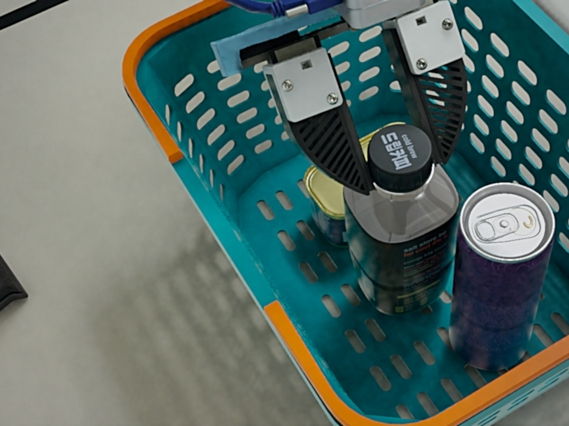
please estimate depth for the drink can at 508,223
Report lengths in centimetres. about 56.0 cm
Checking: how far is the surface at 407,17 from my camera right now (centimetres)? about 55.7 cm
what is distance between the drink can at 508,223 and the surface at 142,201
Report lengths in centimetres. about 33.5 cm
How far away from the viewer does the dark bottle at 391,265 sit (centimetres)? about 61.4 cm
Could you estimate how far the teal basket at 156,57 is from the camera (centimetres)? about 65.6 cm
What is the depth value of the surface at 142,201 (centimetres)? about 78.5 cm
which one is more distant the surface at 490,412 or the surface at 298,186 the surface at 298,186
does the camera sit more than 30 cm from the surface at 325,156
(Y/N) Y
